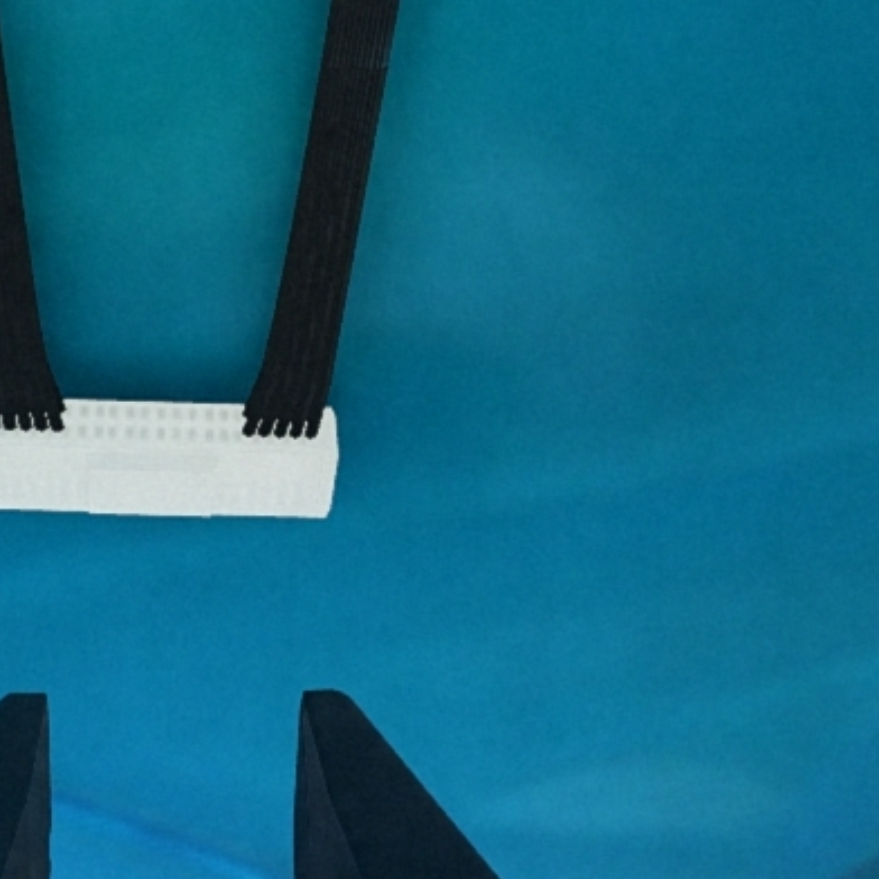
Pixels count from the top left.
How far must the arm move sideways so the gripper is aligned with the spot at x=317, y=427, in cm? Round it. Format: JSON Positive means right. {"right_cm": 1}
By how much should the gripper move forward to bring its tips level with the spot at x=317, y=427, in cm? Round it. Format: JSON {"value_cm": 2}
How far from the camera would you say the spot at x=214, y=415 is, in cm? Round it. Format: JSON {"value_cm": 13}
